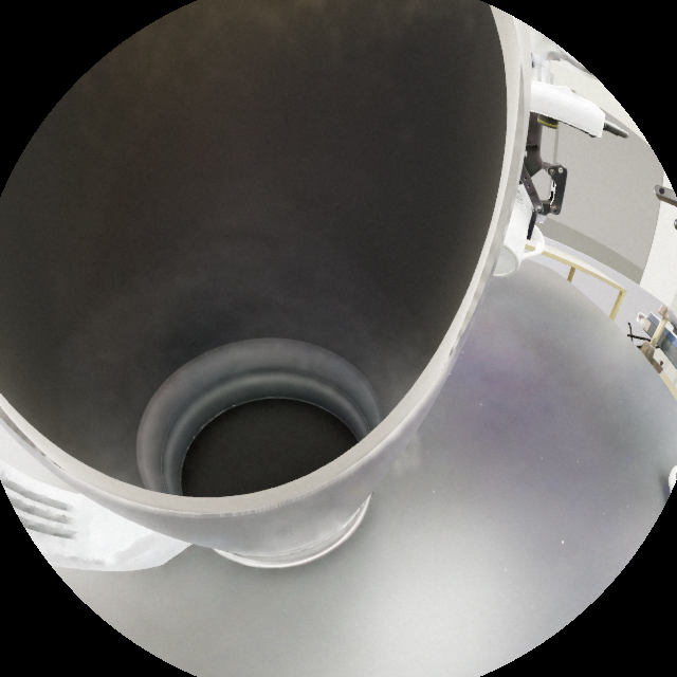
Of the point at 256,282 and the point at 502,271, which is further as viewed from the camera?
the point at 502,271

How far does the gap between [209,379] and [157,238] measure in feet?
0.20

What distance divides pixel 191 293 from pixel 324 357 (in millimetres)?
56

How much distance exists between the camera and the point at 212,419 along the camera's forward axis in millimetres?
106

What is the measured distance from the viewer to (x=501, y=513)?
2.84 inches

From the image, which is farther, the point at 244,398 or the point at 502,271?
the point at 502,271

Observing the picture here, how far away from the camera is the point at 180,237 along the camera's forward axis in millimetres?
68

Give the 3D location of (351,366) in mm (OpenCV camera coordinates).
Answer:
(5, 10, 91)

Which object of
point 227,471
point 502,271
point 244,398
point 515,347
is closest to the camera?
point 227,471

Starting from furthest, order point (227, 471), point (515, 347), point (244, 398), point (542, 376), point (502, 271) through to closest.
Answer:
point (502, 271) > point (515, 347) > point (542, 376) > point (244, 398) > point (227, 471)

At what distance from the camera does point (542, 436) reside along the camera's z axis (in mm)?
103

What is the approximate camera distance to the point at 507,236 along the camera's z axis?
205 mm

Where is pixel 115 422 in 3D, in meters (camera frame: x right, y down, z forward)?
(-0.059, 0.022, 0.046)

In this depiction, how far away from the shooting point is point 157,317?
6.9cm

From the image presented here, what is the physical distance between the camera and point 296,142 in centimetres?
6.3

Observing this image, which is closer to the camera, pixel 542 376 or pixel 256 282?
pixel 256 282

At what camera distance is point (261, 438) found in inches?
4.07

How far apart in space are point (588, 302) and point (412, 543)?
567mm

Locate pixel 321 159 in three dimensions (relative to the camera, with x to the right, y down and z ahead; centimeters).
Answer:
(-0.5, -5.5, 6.4)

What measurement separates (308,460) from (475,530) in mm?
76

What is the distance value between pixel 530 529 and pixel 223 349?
0.500 feet

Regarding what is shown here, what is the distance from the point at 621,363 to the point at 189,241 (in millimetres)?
403

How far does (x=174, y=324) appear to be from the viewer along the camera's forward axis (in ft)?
0.25
